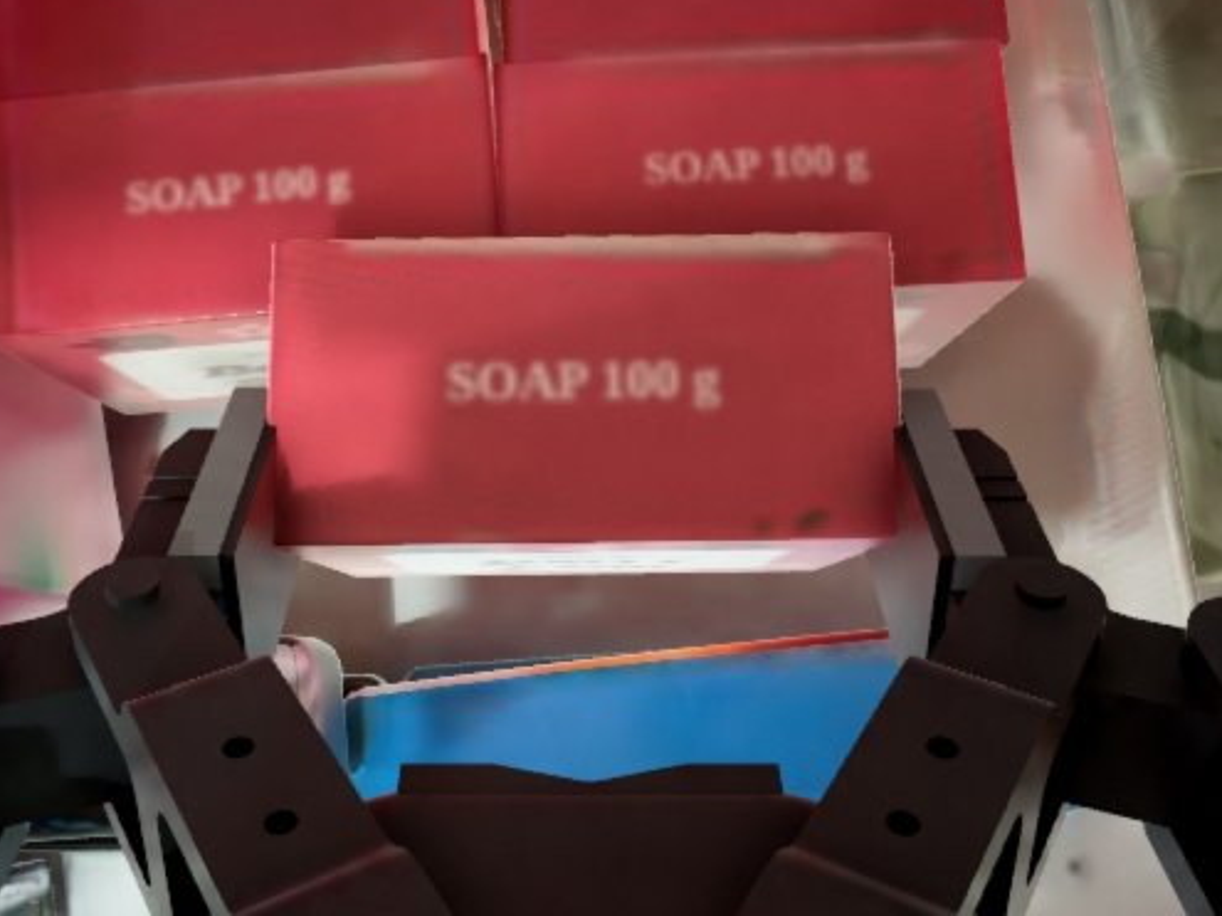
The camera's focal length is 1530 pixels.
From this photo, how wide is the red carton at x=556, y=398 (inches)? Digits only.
2.8
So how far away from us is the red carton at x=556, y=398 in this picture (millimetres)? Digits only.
172
